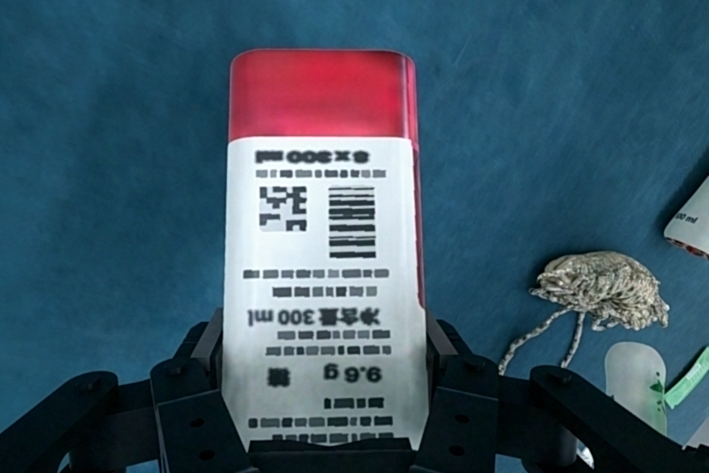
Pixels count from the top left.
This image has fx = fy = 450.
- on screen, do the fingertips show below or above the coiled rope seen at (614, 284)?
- below
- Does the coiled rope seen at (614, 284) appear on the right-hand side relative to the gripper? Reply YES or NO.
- YES
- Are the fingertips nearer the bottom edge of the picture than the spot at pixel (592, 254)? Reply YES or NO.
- YES
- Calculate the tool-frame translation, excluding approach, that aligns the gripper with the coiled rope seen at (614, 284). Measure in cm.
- 24.4 centimetres to the right, 5.6 centimetres down
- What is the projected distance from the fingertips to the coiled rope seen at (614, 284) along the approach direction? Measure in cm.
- 19.9 centimetres
